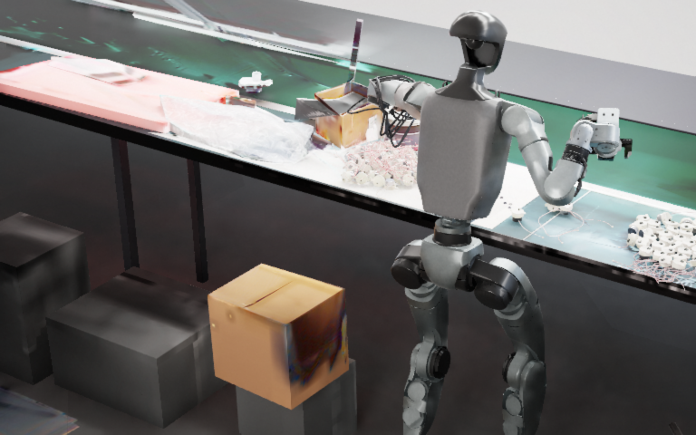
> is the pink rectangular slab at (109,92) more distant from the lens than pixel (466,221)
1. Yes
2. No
1. Yes
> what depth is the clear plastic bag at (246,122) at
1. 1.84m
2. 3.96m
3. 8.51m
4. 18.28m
2. 3.96m
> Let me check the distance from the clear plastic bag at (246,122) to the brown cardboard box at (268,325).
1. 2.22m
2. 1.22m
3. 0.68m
3. 0.68m
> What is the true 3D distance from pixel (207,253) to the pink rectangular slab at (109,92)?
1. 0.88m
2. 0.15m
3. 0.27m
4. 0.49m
1. 0.88m
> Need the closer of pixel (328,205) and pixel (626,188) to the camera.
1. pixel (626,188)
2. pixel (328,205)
1. pixel (626,188)
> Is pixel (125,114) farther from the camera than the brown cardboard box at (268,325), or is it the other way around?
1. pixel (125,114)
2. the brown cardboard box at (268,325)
1. pixel (125,114)
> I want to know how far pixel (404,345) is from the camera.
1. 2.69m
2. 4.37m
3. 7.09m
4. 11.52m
2. 4.37m
